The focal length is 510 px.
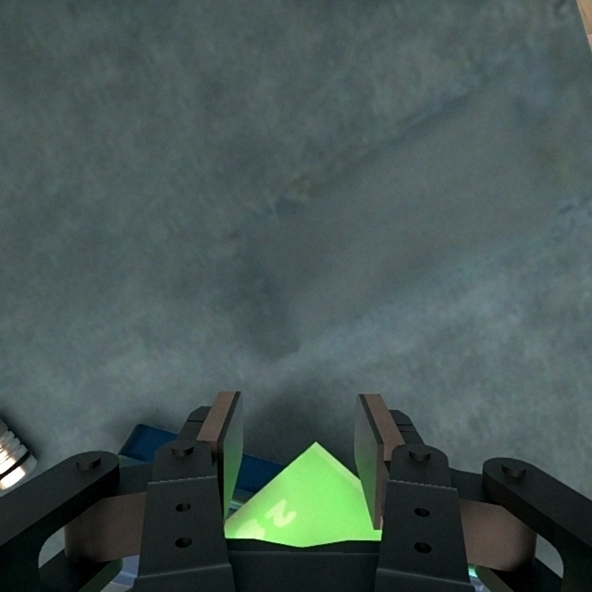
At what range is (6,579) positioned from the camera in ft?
0.268

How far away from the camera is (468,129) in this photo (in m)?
0.199

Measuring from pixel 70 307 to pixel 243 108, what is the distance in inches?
4.34

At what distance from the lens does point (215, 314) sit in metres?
0.219

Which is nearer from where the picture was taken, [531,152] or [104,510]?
[104,510]

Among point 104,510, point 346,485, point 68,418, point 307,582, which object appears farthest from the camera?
point 68,418

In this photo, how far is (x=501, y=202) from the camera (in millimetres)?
206

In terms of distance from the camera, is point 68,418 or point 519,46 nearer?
point 519,46

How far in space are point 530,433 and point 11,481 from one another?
0.230 m

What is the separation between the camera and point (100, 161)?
0.667ft

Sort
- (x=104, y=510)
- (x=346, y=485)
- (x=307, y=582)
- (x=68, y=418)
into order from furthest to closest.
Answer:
1. (x=68, y=418)
2. (x=346, y=485)
3. (x=104, y=510)
4. (x=307, y=582)

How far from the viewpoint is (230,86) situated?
196 millimetres

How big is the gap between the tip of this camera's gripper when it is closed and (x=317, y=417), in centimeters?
8.1

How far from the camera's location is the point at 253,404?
22.9cm

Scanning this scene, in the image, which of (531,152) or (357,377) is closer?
(531,152)

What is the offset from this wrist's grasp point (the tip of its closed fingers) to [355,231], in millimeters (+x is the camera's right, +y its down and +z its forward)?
(23, -66, 58)

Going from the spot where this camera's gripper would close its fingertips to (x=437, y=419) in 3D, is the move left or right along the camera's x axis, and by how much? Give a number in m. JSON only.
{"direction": "right", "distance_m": 0.063}

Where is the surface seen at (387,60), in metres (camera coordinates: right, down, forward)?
(0.034, -0.089, 0.193)

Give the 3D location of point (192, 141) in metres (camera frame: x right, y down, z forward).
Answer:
(-0.041, -0.061, 0.201)

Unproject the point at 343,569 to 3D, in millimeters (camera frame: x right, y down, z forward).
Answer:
(7, 41, 78)

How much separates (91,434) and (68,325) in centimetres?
5.2

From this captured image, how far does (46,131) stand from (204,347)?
0.107 metres

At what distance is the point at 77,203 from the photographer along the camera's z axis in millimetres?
208

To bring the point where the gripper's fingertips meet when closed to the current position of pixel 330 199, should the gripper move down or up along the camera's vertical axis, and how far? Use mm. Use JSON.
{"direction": "up", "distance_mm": 79}

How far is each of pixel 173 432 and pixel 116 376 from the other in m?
0.036

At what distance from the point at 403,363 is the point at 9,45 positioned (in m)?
0.201

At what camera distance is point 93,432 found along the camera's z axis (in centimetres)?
23.3
